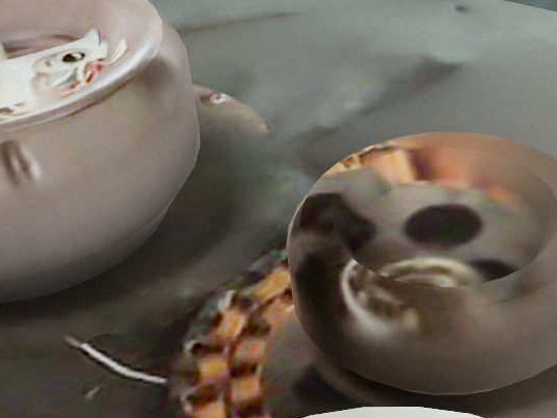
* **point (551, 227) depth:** 42.4cm
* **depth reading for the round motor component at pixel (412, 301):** 39.4cm
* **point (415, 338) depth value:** 39.2cm
